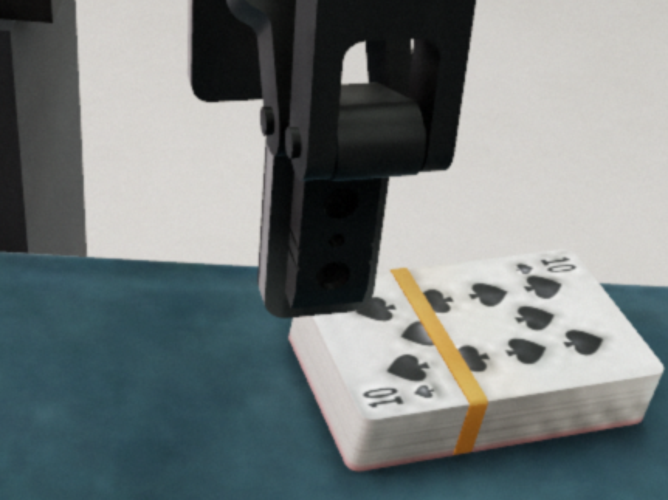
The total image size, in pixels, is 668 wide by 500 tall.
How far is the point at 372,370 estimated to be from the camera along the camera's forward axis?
12.57 inches

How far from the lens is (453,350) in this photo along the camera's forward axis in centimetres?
32.8

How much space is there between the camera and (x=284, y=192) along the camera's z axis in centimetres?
22.4

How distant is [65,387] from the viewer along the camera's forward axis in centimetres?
32.9

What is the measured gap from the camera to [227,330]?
0.355 m

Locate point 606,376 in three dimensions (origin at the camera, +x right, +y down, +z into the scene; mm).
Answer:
(71, 33, 326)

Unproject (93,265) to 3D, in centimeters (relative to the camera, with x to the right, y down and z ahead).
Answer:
(-7.3, 0.5, 37.4)

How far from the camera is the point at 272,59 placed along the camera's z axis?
209 mm

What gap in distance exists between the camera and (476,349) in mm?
330

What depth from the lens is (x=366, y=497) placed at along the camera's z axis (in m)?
0.307

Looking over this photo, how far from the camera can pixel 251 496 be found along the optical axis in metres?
0.303

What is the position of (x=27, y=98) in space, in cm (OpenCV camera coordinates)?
(-13.3, -6.6, 53.8)

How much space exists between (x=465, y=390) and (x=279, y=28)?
136 mm
